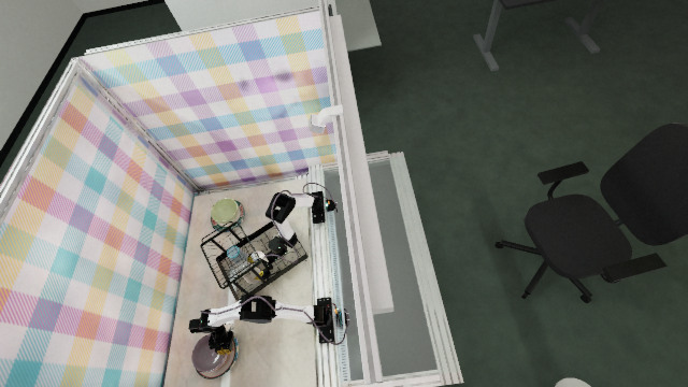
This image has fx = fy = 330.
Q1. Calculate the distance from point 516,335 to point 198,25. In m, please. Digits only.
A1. 2.96

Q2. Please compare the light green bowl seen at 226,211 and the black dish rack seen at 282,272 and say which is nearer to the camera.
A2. black dish rack

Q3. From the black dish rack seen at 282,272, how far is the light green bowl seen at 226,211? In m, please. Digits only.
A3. 0.55

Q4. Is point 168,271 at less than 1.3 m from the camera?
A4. No

